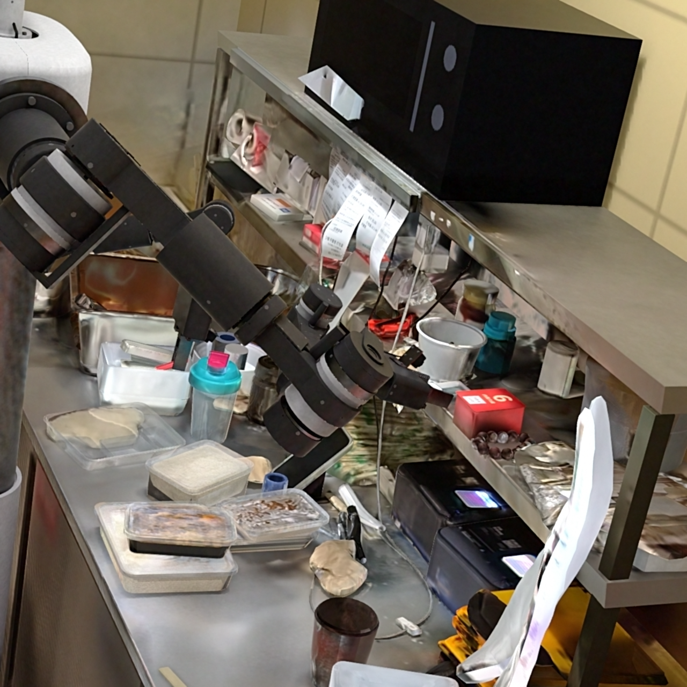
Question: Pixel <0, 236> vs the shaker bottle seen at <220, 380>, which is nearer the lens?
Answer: Should be pixel <0, 236>.

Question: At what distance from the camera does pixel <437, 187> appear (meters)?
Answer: 2.46 m, roughly.

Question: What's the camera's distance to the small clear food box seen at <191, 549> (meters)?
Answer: I'd say 2.33 m.

